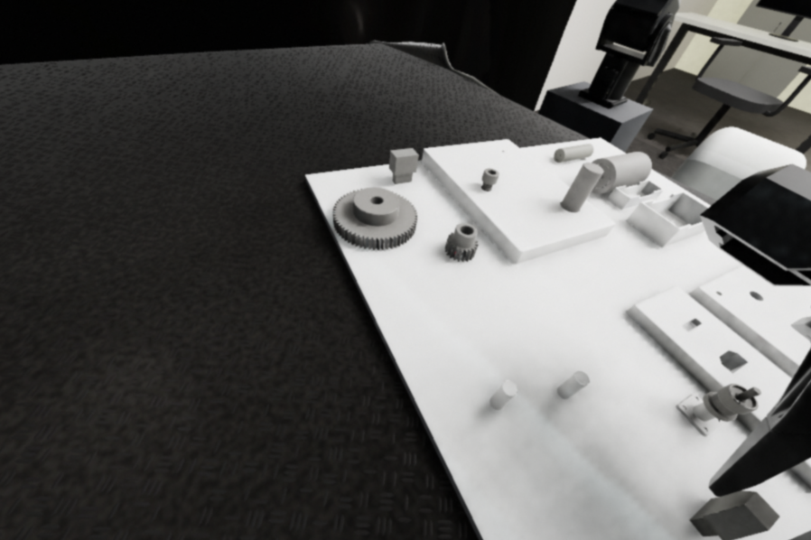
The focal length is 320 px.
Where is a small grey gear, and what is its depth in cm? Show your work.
Pixel: (455, 248)
Endpoints: (456, 259), (468, 223)
Apparent span = √((468 − 456)² + (259 − 223)²) = 38 px
Physical span ≈ 2.6 cm
Distance from the camera = focal length × physical span / apparent span = 320 × 2.6 / 38 = 21.9 cm
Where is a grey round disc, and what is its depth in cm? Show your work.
Pixel: (380, 213)
Endpoints: (333, 218), (417, 218)
Apparent span = 417 − 333 = 84 px
Physical span ≈ 6.0 cm
Distance from the camera = focal length × physical span / apparent span = 320 × 6.0 / 84 = 22.9 cm
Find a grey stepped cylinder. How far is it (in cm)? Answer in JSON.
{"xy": [721, 405], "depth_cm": 15.7}
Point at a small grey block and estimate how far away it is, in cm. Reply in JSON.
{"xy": [724, 516], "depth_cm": 12.6}
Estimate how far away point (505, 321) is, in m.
0.196
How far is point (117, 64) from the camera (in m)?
0.372
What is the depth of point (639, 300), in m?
0.226
